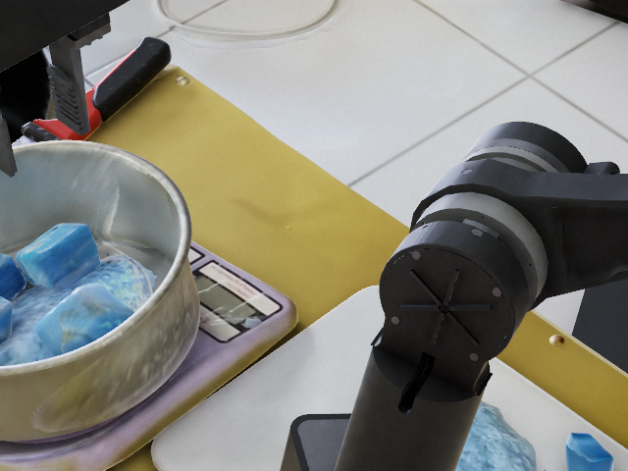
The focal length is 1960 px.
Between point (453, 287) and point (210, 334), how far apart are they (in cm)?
48.0

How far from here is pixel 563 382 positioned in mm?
1189

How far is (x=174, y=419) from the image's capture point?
46.79 inches

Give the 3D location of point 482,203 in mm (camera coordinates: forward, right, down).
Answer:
(760, 65, -12)

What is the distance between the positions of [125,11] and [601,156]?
50.7 centimetres

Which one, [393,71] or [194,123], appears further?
[393,71]

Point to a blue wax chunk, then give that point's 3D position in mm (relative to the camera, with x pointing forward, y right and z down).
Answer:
[53, 263], at (1203, -160, 17)

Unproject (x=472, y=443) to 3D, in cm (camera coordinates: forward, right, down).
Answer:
(112.9, 9.1, 11.9)

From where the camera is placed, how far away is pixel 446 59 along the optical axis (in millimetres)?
1810

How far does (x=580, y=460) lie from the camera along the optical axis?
3.635 ft

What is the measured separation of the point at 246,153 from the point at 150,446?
0.267 meters

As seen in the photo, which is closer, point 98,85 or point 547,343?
point 547,343

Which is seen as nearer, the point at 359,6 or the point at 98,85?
the point at 98,85

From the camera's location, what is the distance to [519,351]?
3.971 feet

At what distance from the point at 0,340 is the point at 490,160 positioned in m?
0.487

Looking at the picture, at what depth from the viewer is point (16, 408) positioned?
1.120 m

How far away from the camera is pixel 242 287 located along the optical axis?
1.246m

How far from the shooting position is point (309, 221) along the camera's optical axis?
51.72 inches
